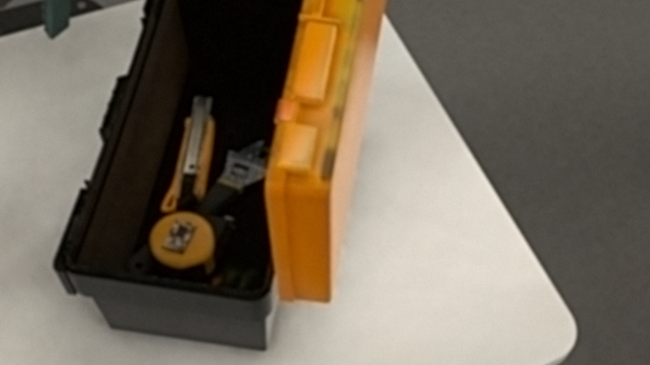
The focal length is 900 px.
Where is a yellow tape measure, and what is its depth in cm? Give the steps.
Location: (193, 244)
Opposite edges: (148, 241), (221, 251)
Size in pixels = √((221 − 148)² + (251 − 241)²) = 74 px
Real size ≈ 6.8 cm
Distance from the camera = focal length × real size / size in pixels = 900 × 6.8 / 74 = 82.7 cm
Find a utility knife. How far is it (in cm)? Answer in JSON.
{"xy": [197, 136], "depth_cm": 94.3}
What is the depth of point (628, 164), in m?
1.97
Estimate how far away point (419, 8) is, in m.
2.09
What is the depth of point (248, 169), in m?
0.94
